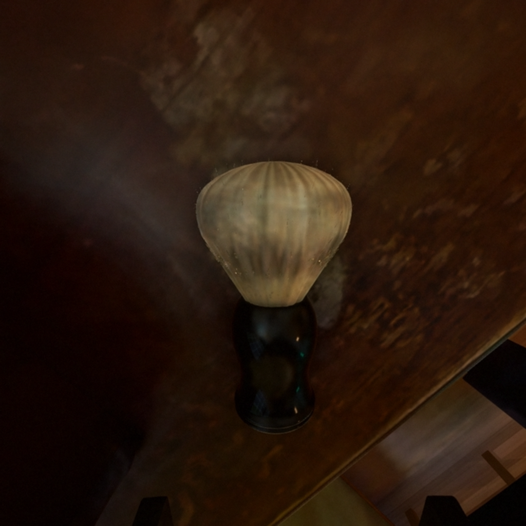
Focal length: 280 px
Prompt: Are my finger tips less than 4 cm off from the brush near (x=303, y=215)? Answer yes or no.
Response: no

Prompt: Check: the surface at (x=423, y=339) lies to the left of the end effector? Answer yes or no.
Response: no

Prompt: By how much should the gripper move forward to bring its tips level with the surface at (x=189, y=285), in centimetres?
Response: About 7 cm.

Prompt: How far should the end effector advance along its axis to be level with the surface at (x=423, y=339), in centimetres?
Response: About 6 cm along the axis.

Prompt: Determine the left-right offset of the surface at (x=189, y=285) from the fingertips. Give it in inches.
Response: It's 2 in left.

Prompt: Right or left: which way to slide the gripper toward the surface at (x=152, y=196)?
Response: It's left for the surface at (x=152, y=196).

